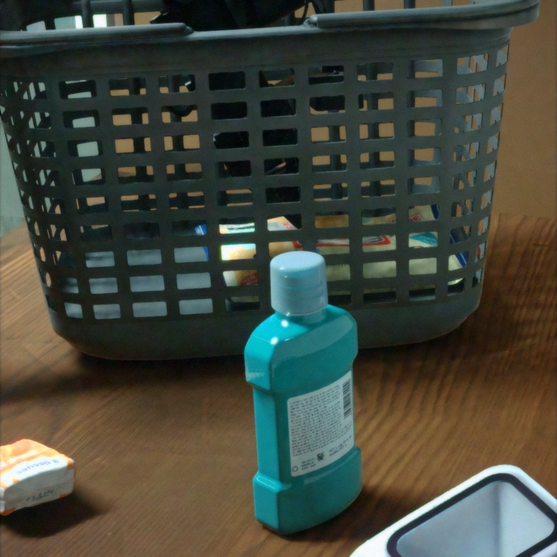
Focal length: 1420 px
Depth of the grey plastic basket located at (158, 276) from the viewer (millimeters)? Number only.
1251

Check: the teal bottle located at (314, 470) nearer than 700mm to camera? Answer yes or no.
no

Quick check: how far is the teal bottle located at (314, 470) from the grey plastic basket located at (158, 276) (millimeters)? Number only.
408

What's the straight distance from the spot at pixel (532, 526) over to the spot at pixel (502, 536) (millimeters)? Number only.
28

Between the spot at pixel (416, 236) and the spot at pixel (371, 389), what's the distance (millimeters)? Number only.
182

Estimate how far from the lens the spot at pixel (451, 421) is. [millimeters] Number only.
1024

